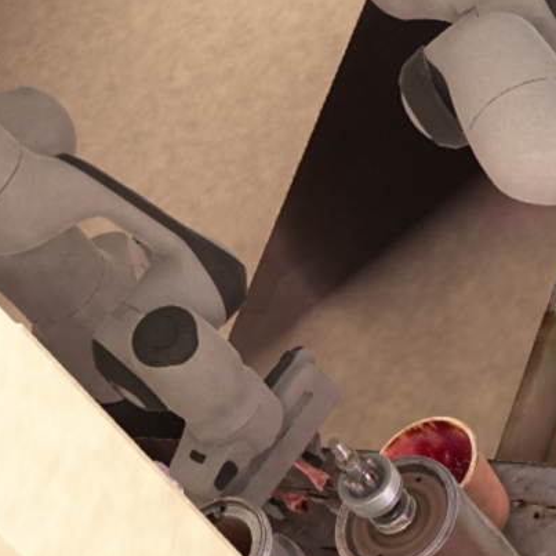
Input: The point at x=297, y=108 or the silver armature at x=392, y=513, which one's closer?
Output: silver armature at x=392, y=513
Input: The point at x=144, y=98 or the point at x=440, y=512, which one's closer?
Output: point at x=440, y=512
Input: The point at x=104, y=530 or the point at x=442, y=491, which one's closer?
Output: point at x=104, y=530
Input: The point at x=417, y=524 or the point at x=272, y=108, which one's closer?
Output: point at x=417, y=524
Input: What is the direct line distance between the point at x=442, y=491 and the silver armature at x=392, y=513, in m? Number only.
Output: 0.06
